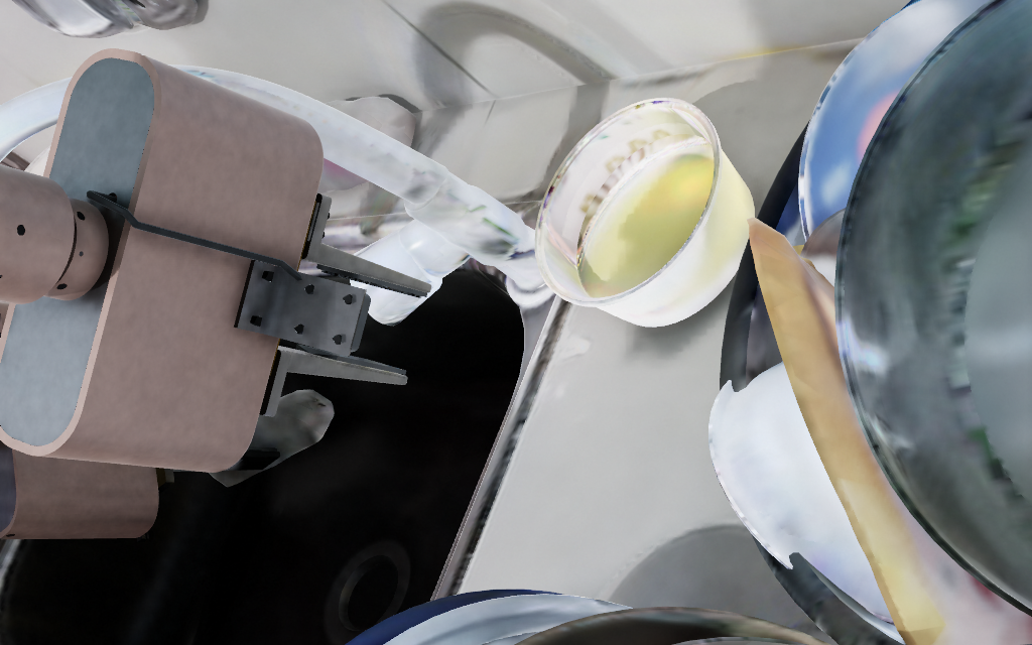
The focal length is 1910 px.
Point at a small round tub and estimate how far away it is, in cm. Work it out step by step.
Location: (643, 179)
Endpoints: (613, 315), (685, 100)
Span in the image = sqrt((685 - 613)**2 + (315 - 100)**2) = 227 px
Physical span ~ 11.2 cm
Depth = focal length * physical span / span in the image = 1910 * 11.2 / 227 = 94.2 cm
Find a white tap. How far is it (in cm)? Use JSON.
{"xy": [450, 216], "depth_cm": 98.3}
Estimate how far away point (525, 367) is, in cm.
100.4
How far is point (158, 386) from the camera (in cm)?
71.1
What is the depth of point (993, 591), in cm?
63.3
